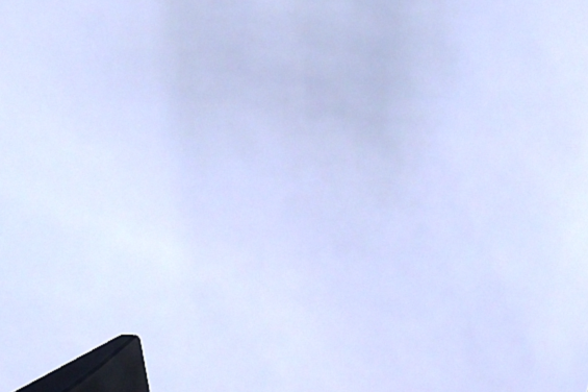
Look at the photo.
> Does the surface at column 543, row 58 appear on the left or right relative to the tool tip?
right
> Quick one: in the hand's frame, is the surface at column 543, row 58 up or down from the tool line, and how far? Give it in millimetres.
11 millimetres up
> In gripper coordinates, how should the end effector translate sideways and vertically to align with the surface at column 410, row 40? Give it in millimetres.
10 millimetres right, 18 millimetres up
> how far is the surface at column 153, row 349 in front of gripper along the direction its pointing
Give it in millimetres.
153 millimetres
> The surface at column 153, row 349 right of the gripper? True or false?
false
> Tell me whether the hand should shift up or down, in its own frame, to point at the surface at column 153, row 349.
down
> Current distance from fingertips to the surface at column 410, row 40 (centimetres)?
15.1 centimetres
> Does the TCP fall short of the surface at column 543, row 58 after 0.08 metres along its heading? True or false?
true
